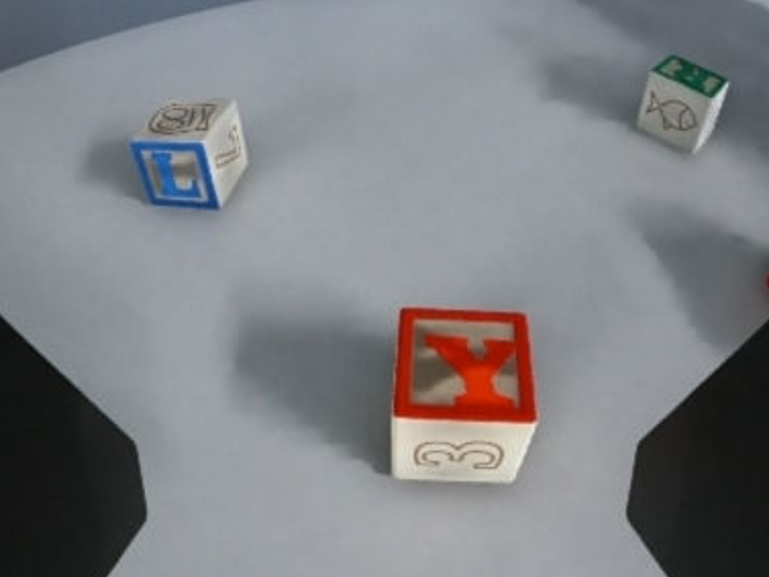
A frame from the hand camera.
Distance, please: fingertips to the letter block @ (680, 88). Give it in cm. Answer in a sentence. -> The separation between the fingertips and the letter block @ (680, 88) measures 22.4cm.
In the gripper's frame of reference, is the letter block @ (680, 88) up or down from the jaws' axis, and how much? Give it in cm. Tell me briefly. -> Move the gripper 8.9cm up.
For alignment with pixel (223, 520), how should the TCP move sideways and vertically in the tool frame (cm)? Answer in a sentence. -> The gripper is lined up with pixel (223, 520) once it moves 4.0cm left and 3.9cm down.
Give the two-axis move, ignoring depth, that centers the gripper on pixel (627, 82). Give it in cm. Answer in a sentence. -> In the plane at right angles to the fingers, the tool must move to align with pixel (627, 82) by 12.4cm right and 10.2cm up.
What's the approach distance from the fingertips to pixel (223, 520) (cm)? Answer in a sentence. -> In the gripper's forward direction, the gap from the tips to pixel (223, 520) measures 5.5cm.
